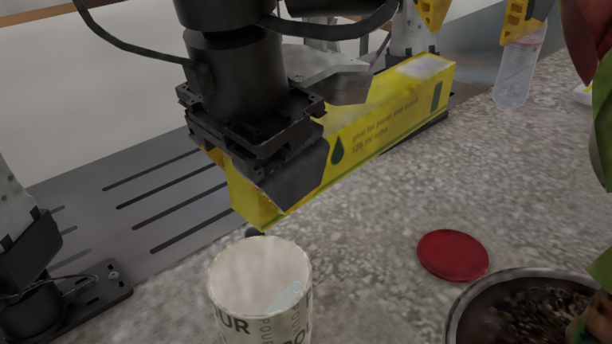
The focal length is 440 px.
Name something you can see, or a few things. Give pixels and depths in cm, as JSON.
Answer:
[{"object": "drinking straw", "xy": [293, 287], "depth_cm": 33.2}, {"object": "red round coaster", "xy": [439, 251], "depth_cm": 56.1}]

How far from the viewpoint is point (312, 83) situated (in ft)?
0.960

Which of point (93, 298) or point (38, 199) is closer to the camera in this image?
point (93, 298)

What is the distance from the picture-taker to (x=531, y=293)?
33.1cm

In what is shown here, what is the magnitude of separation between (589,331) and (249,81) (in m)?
0.247

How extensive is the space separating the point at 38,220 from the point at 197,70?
279 mm

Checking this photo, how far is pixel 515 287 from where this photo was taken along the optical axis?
1.103ft

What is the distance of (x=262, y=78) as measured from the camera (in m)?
0.258

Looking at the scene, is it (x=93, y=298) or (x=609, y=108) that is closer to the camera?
(x=609, y=108)

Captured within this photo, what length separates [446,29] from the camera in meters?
1.222

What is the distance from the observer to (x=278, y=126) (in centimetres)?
26.6

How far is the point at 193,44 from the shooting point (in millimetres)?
249

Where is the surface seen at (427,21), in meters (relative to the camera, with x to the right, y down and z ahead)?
(0.136, -0.168, 0.494)

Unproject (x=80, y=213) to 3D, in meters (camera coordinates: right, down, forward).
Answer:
(-0.331, 0.061, 0.651)

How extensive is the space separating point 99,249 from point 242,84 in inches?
17.35

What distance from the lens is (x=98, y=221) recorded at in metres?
0.635

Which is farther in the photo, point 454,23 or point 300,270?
point 454,23

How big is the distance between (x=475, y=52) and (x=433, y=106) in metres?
0.729
